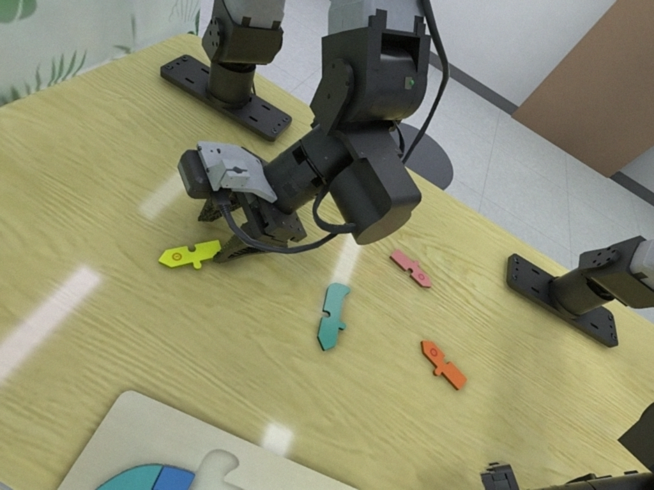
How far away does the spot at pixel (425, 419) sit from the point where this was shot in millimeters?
395 mm

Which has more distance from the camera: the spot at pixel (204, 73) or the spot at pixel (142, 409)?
The spot at pixel (204, 73)

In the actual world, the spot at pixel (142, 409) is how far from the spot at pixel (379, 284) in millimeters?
297 mm

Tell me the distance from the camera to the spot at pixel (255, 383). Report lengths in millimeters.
353 mm

